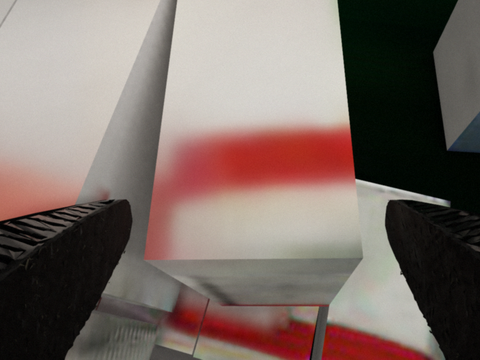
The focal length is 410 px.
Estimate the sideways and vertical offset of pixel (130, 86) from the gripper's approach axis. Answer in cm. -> Shift 4.6 cm left and 3.1 cm up.
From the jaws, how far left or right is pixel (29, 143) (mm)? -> About 76 mm left.
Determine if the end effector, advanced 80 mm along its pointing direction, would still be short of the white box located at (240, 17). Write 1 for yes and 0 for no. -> 0
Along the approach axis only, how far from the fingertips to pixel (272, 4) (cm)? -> 4.6 cm forward.
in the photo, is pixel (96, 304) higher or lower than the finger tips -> Pixel (96, 304) is lower in the photo.
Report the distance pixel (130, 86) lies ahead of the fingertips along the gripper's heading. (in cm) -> Pixel (130, 86): 3.0 cm.
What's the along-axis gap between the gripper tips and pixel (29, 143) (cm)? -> Pixel (29, 143) is 1.3 cm ahead.
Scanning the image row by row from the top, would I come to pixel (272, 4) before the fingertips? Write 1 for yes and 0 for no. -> 1.
